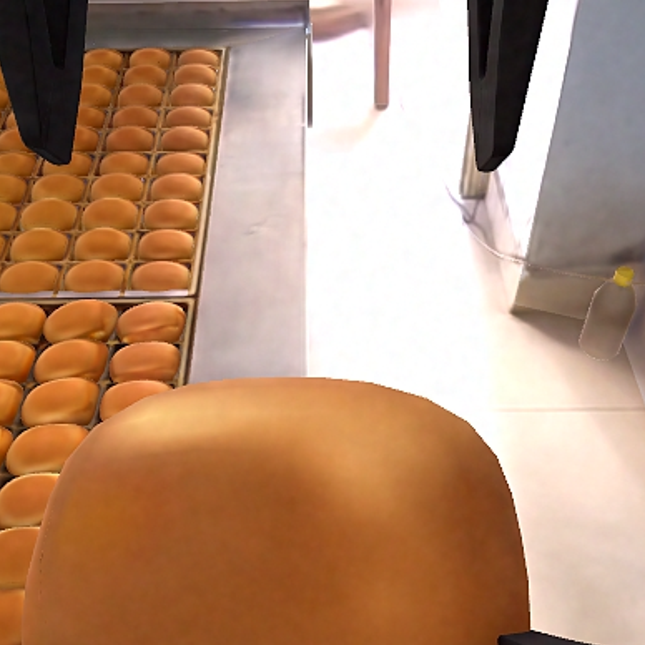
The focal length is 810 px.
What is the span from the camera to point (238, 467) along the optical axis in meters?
0.090

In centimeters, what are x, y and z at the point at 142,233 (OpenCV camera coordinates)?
(-19.1, -9.4, 85.9)

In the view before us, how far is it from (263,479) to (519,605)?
0.031m

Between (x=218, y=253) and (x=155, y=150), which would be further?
(x=155, y=150)

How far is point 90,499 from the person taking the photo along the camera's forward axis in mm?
91

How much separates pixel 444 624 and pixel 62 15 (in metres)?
0.117

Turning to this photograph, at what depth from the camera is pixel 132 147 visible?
0.963 meters

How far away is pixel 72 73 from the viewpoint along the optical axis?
0.141 metres

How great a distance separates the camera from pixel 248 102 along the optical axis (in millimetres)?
1039

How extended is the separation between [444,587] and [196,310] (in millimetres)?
705

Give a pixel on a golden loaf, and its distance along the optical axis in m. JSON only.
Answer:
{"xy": [183, 216], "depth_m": 0.868}

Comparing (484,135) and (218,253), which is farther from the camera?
(218,253)

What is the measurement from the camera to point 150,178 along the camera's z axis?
926 mm

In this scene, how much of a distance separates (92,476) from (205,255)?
751 millimetres

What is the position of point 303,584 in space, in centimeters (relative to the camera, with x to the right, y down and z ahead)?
(-0.2, 2.6, 8.2)

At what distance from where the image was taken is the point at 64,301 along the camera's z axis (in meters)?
0.782

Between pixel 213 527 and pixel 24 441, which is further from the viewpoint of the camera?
pixel 24 441

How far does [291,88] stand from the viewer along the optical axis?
106.1 centimetres
